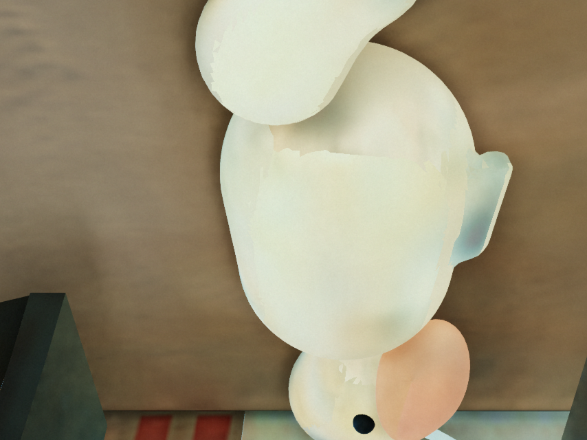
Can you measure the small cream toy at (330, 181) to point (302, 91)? 1.5 cm.
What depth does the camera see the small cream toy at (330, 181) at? 9.1 cm.
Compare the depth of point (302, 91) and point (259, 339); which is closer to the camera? Point (302, 91).
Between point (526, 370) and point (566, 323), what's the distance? 1.3 cm.
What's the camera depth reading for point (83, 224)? 13.2 cm.
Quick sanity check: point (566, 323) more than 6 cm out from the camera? Yep.
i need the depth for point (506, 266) 13.5 cm.
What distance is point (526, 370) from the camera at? 15.1 cm.
